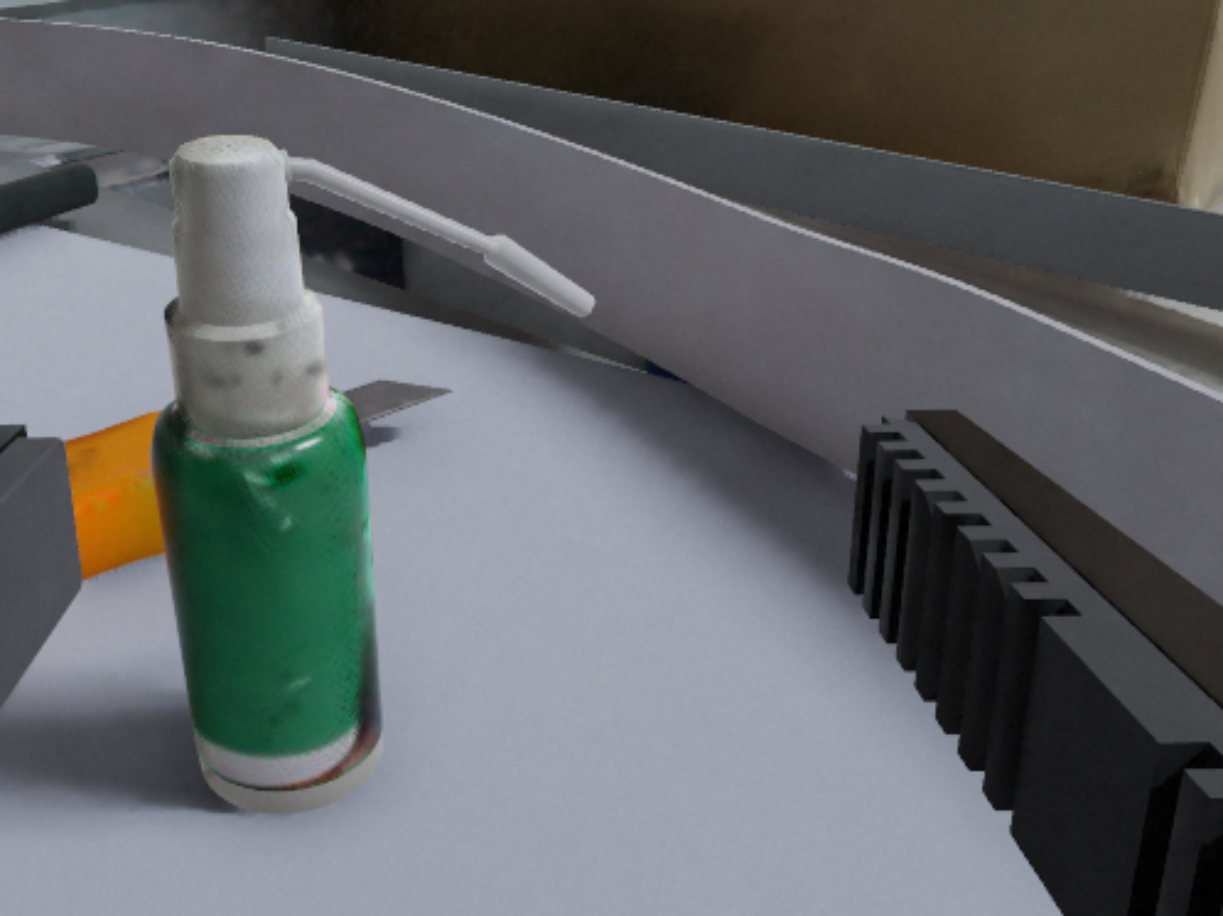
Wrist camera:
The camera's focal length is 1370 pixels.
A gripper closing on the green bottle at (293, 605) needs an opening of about one inch.
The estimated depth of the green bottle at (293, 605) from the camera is eight inches.
